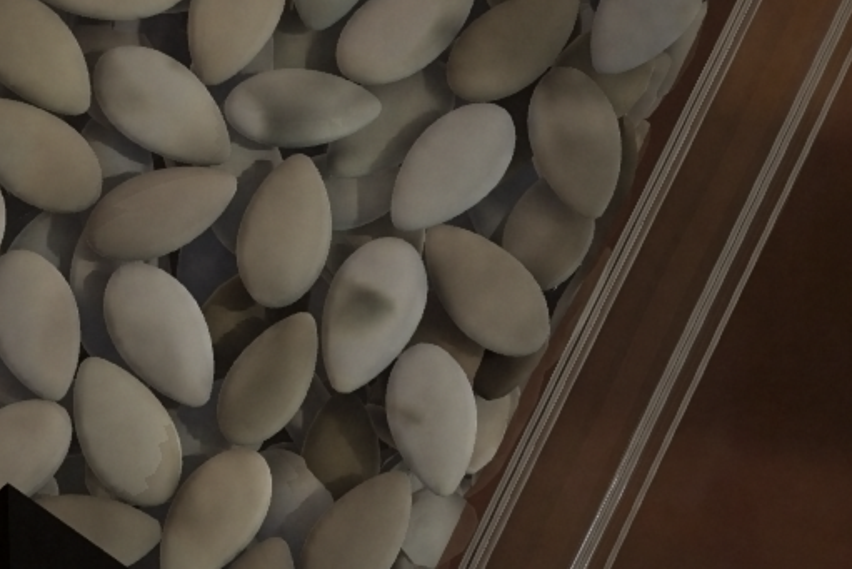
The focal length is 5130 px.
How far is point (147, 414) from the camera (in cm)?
57.0
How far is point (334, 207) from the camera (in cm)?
58.4
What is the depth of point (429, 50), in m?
0.587
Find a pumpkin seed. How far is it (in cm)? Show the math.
Pixel: (300, 207)
Endpoints: (254, 298), (318, 171)
Size in pixels = sqrt((318 - 254)^2 + (298 - 171)^2) = 142 px
Actual size: about 1.7 cm
Distance from the camera = focal length * actual size / size in pixels = 5130 * 1.7 / 142 = 61.4 cm
